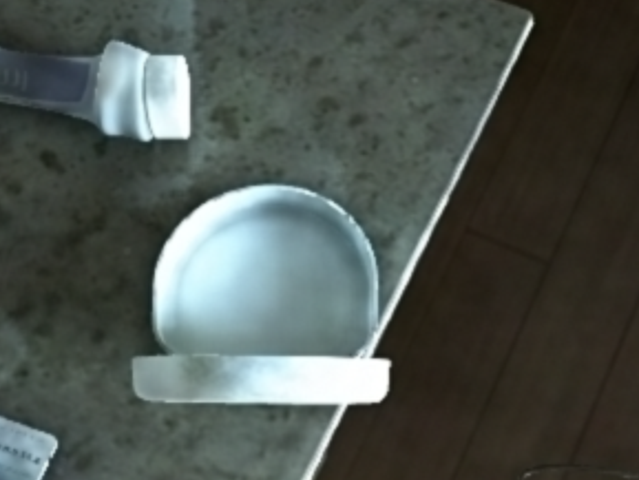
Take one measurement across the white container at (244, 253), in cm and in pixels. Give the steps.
Actual span ≈ 8.1 cm
Opposite edges: (153, 295), (378, 295)
Span in pixels = 378 − 153 = 225 px
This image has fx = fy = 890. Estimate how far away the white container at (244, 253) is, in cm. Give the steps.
Distance = focal length × actual span / span in pixels = 890 × 8.1 / 225 = 32.0 cm
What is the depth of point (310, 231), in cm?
33.4
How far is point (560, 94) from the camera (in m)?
1.326
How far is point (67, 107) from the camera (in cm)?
34.4
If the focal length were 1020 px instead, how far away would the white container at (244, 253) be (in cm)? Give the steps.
Distance = focal length × actual span / span in pixels = 1020 × 8.1 / 225 = 36.7 cm
